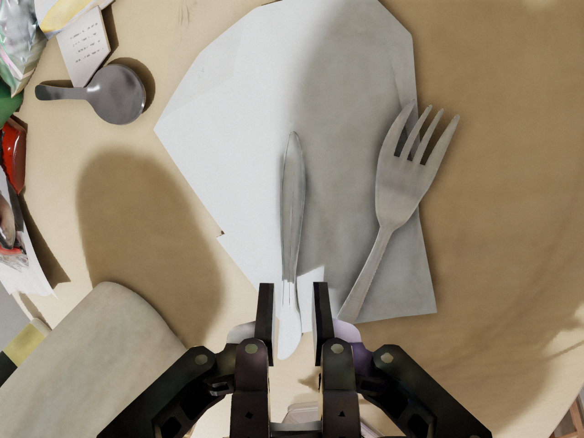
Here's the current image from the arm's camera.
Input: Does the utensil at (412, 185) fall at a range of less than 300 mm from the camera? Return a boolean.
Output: True
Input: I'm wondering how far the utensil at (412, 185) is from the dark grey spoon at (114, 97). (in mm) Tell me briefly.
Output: Somewhere around 166 mm.
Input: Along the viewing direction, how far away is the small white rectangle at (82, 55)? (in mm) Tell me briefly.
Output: I'd estimate 130 mm.
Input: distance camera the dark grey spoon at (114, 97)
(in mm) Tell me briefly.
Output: Its depth is about 145 mm.
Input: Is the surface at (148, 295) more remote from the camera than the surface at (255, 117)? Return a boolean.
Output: True
